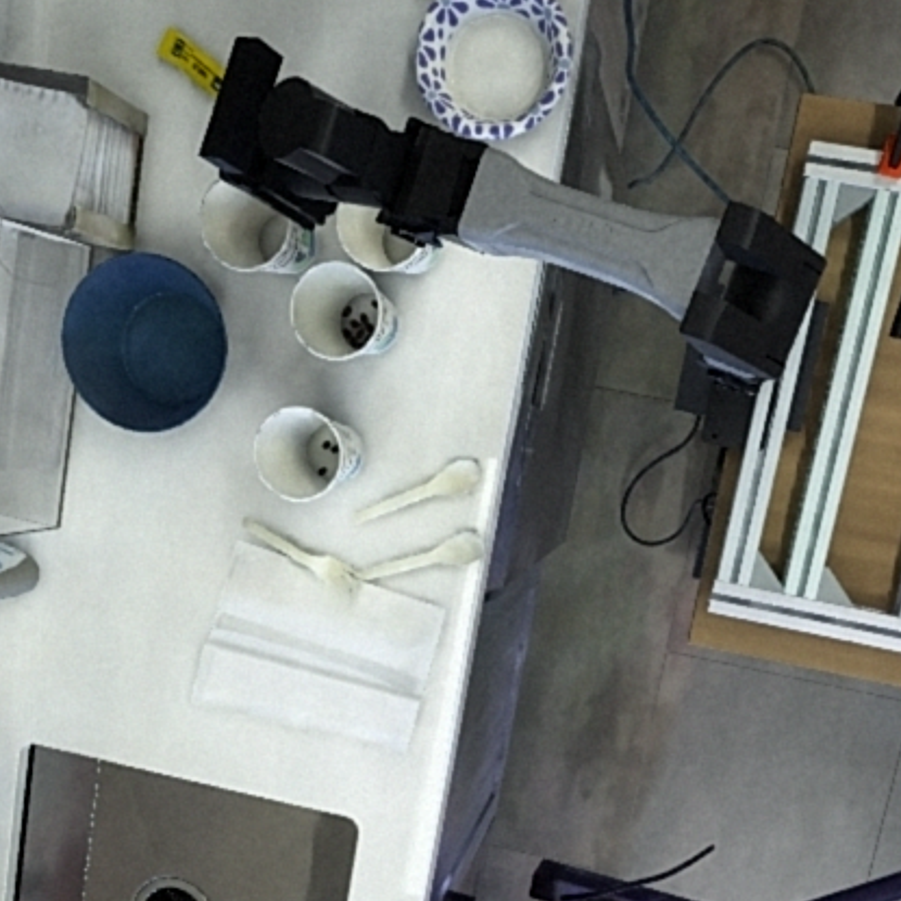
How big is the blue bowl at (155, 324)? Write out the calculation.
Real size ≈ 17.7 cm
Edges: (144, 251), (144, 432)
Size in pixels = 432 − 251 = 181 px
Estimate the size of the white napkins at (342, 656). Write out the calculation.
Real size ≈ 24.8 cm
Edges: (213, 621), (427, 680)
Size in pixels = √((427 − 213)² + (680 − 621)²) = 222 px
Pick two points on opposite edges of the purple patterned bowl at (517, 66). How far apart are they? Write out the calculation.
Real size ≈ 15.0 cm
Edges: (415, 54), (570, 54)
Size in pixels = 570 − 415 = 155 px
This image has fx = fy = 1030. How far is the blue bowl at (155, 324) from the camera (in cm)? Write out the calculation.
Depth = focal length × real size ÷ size in pixels = 1030 × 17.7 ÷ 181 = 100.7 cm
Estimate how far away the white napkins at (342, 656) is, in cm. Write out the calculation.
Depth = focal length × real size ÷ size in pixels = 1030 × 24.8 ÷ 222 = 115.1 cm
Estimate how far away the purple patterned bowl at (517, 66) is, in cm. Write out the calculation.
Depth = focal length × real size ÷ size in pixels = 1030 × 15.0 ÷ 155 = 99.7 cm
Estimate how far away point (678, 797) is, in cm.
198.0
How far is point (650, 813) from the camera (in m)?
1.992
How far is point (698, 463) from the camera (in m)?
1.882
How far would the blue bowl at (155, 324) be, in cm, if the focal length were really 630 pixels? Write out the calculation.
Depth = focal length × real size ÷ size in pixels = 630 × 17.7 ÷ 181 = 61.6 cm
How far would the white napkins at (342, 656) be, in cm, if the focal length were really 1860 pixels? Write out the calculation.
Depth = focal length × real size ÷ size in pixels = 1860 × 24.8 ÷ 222 = 207.8 cm
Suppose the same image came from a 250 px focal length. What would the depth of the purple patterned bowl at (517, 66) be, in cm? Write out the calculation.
Depth = focal length × real size ÷ size in pixels = 250 × 15.0 ÷ 155 = 24.2 cm
